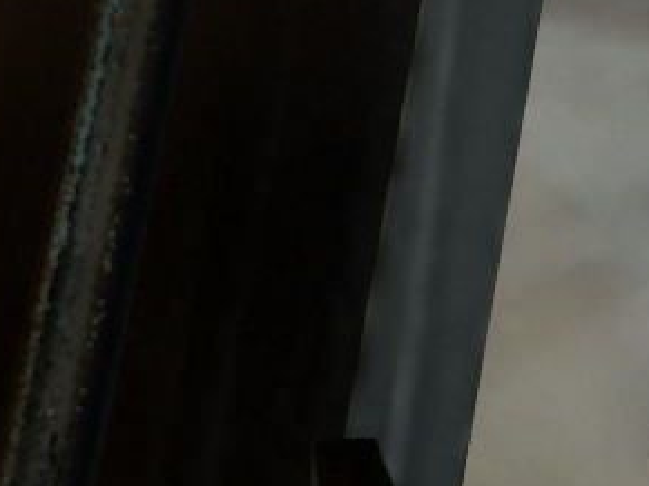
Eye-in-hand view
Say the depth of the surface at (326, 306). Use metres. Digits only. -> 0.225
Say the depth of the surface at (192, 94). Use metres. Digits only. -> 0.306
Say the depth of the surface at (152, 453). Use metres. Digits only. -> 0.276
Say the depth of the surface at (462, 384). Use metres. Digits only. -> 0.218
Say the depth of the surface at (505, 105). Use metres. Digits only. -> 0.226
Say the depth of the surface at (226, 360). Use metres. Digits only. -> 0.255
